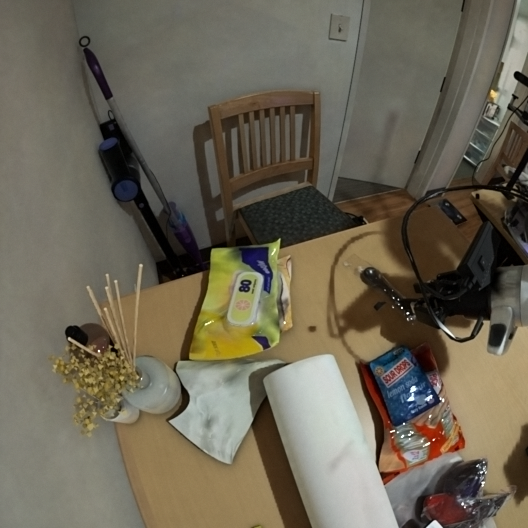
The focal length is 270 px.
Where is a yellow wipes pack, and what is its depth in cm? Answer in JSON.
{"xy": [233, 297], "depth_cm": 41.9}
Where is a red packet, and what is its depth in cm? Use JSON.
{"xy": [411, 447], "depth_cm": 29.3}
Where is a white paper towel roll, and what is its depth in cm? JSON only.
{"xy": [307, 392], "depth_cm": 28.9}
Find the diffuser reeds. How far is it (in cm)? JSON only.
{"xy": [112, 307], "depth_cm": 21.0}
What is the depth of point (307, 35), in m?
0.751
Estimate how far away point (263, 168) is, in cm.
108.0
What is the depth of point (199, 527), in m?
0.246
